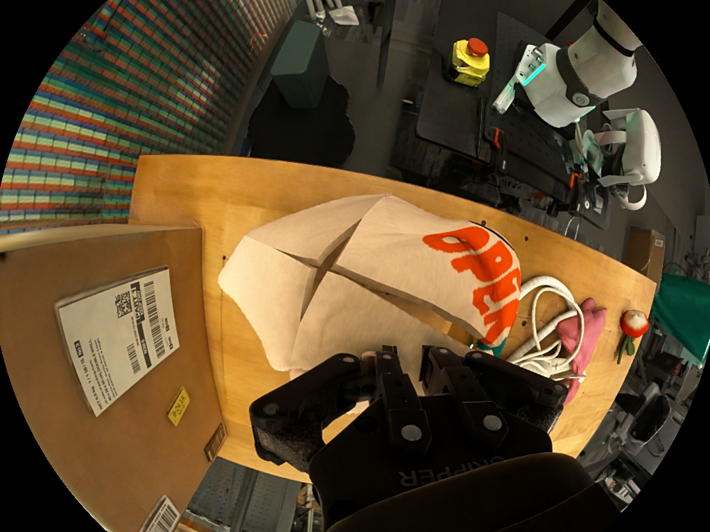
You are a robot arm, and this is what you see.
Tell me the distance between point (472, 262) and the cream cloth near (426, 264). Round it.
around 5 cm
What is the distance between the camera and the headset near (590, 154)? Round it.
around 32 cm
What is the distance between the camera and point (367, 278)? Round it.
around 15 cm
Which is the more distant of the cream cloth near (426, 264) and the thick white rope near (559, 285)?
the thick white rope
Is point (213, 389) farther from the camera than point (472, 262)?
yes
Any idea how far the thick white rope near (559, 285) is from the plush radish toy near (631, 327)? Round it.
around 27 cm
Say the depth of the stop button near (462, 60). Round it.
around 32 cm
